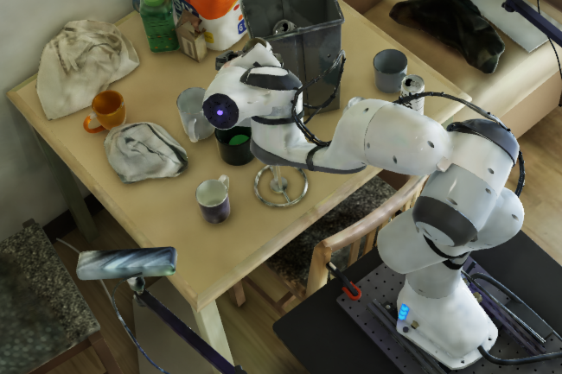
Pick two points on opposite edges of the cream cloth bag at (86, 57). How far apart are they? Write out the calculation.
Physical span ≈ 29.0 cm
Endpoints: (38, 96), (120, 31)
Span in the image = sqrt((120 - 38)^2 + (96 - 31)^2) = 105 px
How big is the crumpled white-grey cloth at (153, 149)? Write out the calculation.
Physical span ≈ 19.0 cm
Endpoints: (107, 157), (180, 145)
Span in the image = sqrt((180 - 107)^2 + (157 - 145)^2) = 74 px
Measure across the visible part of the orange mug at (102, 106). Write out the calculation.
Physical span ≈ 9.8 cm
Endpoints: (99, 92), (107, 129)
Span in the image = sqrt((107 - 99)^2 + (129 - 92)^2) = 38 px
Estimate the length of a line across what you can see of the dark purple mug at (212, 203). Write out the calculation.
Physical span ≈ 10.7 cm
Endpoints: (211, 179), (213, 223)
Span in the image = sqrt((213 - 211)^2 + (223 - 179)^2) = 44 px
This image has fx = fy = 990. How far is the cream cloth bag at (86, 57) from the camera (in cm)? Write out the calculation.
Distance from the camera = focal length * physical span / span in the image = 990 * 29.0 / 105 = 273.4 cm
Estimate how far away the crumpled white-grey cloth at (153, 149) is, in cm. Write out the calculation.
Distance from the camera = focal length * physical span / span in the image = 990 * 19.0 / 74 = 254.2 cm
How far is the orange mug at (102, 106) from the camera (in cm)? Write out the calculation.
Distance from the camera = focal length * physical span / span in the image = 990 * 9.8 / 38 = 255.3 cm
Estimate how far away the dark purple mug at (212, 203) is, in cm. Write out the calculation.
Distance from the camera = focal length * physical span / span in the image = 990 * 10.7 / 44 = 240.8 cm
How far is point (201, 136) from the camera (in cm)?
256.9
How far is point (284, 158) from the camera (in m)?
1.80
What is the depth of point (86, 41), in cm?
273.0
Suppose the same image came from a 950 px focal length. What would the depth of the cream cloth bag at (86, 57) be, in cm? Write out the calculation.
Distance from the camera = focal length * physical span / span in the image = 950 * 29.0 / 105 = 262.4 cm
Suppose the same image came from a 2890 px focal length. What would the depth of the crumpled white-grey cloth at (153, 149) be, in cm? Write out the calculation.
Distance from the camera = focal length * physical span / span in the image = 2890 * 19.0 / 74 = 742.0 cm
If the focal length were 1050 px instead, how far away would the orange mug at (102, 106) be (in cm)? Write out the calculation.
Distance from the camera = focal length * physical span / span in the image = 1050 * 9.8 / 38 = 270.8 cm
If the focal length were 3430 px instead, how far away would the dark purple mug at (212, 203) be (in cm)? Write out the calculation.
Distance from the camera = focal length * physical span / span in the image = 3430 * 10.7 / 44 = 834.1 cm
